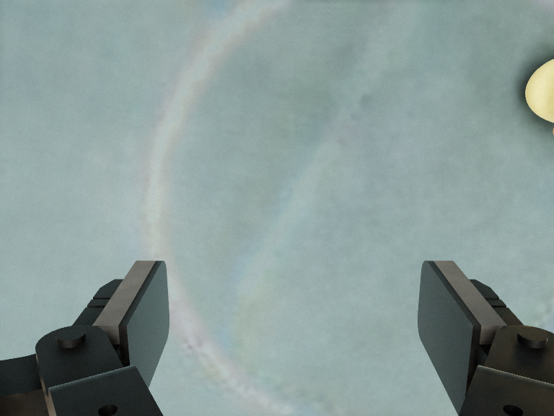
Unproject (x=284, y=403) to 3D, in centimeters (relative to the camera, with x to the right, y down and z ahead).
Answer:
(0.4, 9.3, 26.4)

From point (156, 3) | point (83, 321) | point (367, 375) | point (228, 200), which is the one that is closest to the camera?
point (83, 321)

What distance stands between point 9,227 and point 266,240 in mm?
112

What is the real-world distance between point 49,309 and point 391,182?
162 mm

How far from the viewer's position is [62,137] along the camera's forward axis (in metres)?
0.230

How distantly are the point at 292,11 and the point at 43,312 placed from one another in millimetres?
171

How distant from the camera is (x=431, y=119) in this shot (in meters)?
0.227

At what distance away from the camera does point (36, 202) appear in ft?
0.778

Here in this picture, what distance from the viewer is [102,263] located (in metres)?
0.245

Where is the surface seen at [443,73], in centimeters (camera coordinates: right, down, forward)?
(6.7, -5.4, 22.2)

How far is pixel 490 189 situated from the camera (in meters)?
0.235

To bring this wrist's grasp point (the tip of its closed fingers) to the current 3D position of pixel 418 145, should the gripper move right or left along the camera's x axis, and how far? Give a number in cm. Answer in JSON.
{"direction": "right", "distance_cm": 5.4}

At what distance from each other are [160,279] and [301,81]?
0.385 ft

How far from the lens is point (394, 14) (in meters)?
0.216

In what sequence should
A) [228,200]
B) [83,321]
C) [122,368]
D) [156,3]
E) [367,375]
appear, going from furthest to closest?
[367,375] > [228,200] > [156,3] > [83,321] > [122,368]

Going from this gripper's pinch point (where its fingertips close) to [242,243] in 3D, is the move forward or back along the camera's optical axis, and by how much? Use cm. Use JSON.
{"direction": "forward", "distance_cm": 9.8}

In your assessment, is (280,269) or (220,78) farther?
(280,269)

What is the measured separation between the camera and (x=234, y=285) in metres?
0.248

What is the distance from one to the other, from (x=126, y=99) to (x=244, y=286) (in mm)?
95

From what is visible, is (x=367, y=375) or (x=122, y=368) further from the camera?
(x=367, y=375)

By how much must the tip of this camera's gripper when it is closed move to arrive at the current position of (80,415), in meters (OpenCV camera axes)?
(-0.030, 0.004, -0.073)

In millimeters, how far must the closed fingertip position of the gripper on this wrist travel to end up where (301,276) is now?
103

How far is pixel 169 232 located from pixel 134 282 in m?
0.117

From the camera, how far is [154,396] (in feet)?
0.863

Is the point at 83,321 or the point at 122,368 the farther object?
the point at 83,321

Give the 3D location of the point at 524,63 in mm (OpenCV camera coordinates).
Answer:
(99, -57, 221)

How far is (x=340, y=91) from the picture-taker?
0.224m
